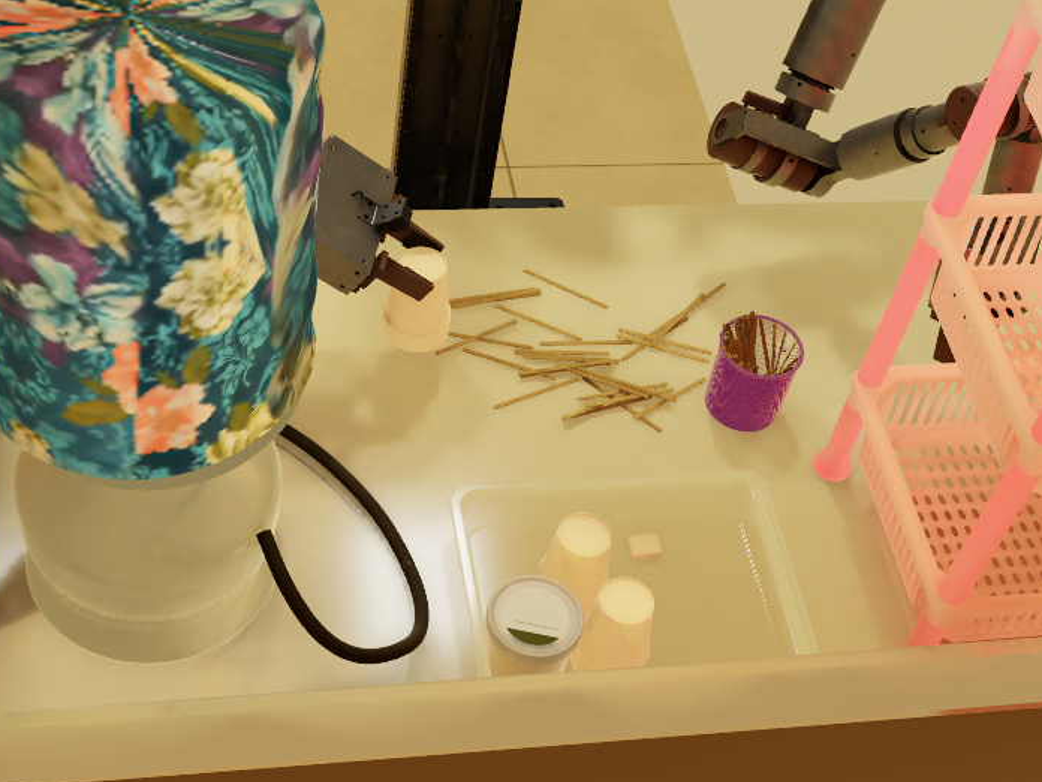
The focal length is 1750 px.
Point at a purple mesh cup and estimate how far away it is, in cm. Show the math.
Location: (761, 408)
Opposite edges: (714, 363), (790, 383)
Size in the image = sqrt((790 - 714)**2 + (383 - 363)**2) = 79 px
Actual size ~ 8.3 cm
Distance from the camera = focal length * actual size / size in the image = 1750 * 8.3 / 79 = 183.9 cm
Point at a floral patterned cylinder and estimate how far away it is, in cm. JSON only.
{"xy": [119, 231], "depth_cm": 115.5}
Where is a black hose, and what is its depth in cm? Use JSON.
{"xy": [346, 652], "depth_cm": 154.7}
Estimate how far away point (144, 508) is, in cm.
151.0
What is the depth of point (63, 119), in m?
1.12
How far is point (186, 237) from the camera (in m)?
1.18
